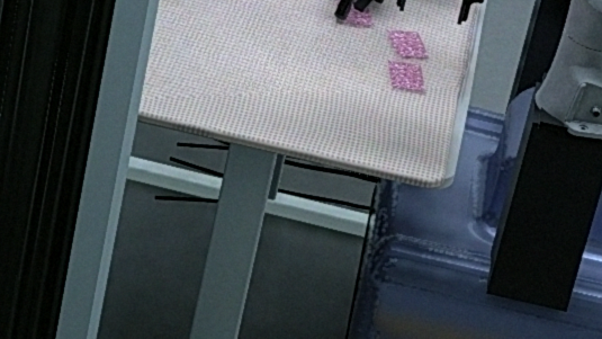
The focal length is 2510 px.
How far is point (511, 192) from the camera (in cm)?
424.5
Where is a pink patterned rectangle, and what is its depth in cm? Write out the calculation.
Pixel: (414, 77)
Edge pixels: (389, 73), (423, 78)
Span in the image = √((423 − 389)² + (78 − 73)²) = 34 px
Physical span ≈ 5.7 cm
Depth = focal length × physical span ÷ span in the image = 2510 × 5.7 ÷ 34 = 420.8 cm
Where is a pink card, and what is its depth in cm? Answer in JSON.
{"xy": [416, 46], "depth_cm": 426.4}
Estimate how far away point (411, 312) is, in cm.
434.3
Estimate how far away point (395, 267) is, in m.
4.32
